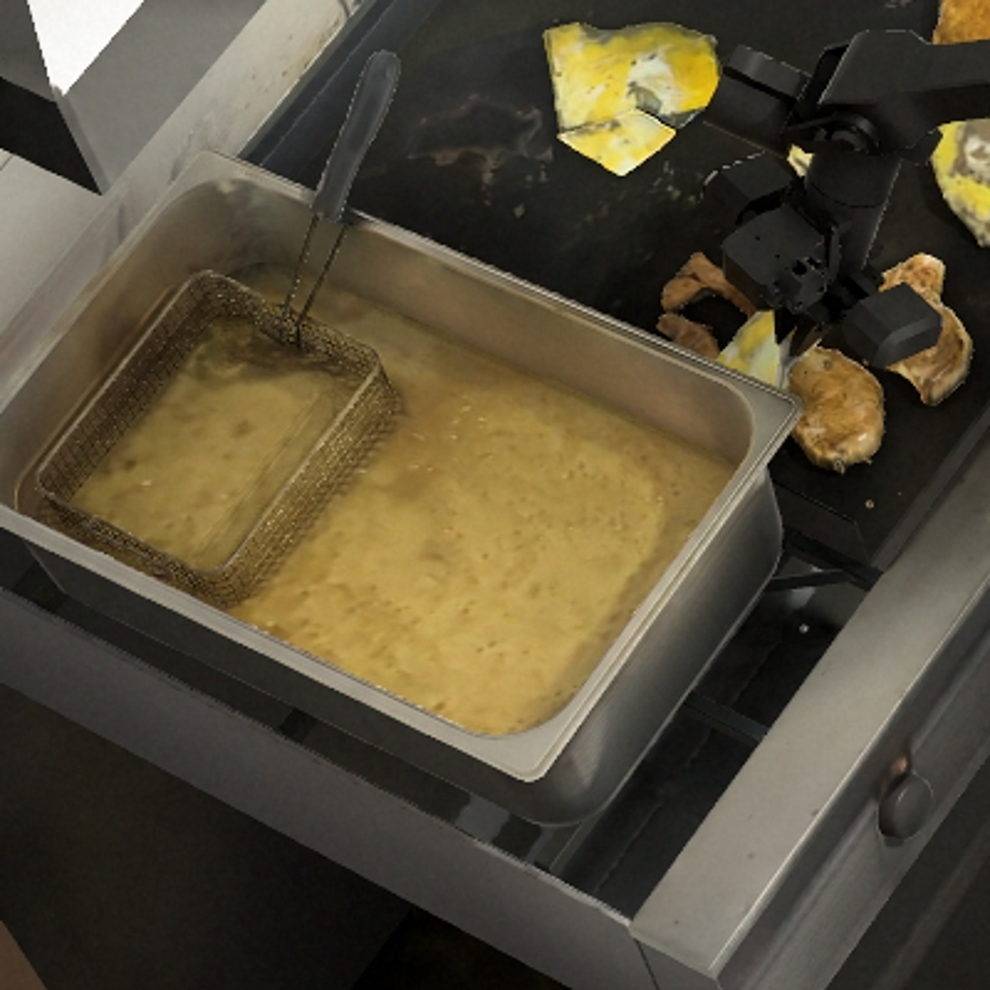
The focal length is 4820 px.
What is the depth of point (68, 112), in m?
2.466
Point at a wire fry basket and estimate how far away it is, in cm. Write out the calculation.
Position in the image: (335, 174)
Edges: (203, 269), (388, 415)
Span in the image = √((388 − 203)² + (415 − 269)²) = 236 px
Real span ≈ 17.3 cm
Depth = focal length × real span ÷ span in the image = 4820 × 17.3 ÷ 236 = 353.3 cm
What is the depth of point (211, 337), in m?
3.410
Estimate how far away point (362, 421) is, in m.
3.342
